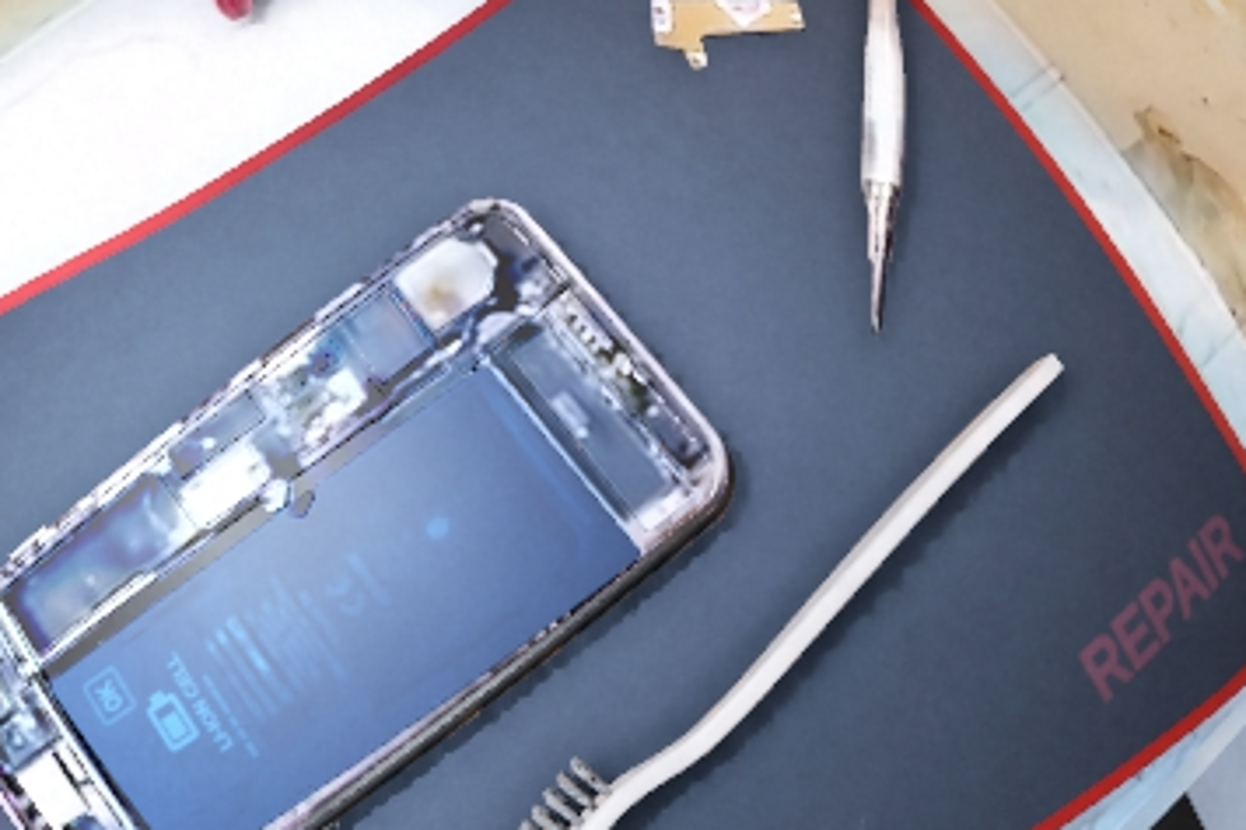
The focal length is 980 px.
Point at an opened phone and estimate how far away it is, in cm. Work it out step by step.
Location: (267, 618)
Endpoints: (192, 412), (447, 736)
Apparent size = √((447 − 192)² + (736 − 412)²) = 412 px
Physical size ≈ 7.8 cm
Distance from the camera = focal length × physical size / apparent size = 980 × 7.8 / 412 = 18.6 cm
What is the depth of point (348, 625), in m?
0.175
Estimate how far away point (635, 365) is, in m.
0.185
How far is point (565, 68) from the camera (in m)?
0.199
